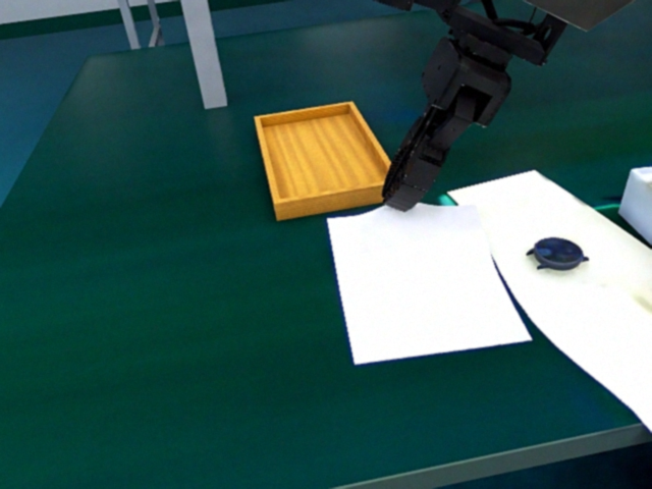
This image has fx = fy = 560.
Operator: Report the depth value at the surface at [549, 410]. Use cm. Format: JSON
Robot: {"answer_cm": 43.5}
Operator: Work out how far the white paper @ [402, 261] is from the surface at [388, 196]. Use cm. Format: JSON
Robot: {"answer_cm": 6.9}
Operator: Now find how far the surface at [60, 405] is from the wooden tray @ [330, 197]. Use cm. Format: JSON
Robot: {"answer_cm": 36.4}
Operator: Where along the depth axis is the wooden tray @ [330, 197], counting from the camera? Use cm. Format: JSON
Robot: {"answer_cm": 67.8}
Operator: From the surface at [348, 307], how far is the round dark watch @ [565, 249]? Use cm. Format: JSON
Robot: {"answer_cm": 23.0}
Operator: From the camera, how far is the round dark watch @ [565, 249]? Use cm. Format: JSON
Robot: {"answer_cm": 56.8}
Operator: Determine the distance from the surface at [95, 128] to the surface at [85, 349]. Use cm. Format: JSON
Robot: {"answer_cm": 55.2}
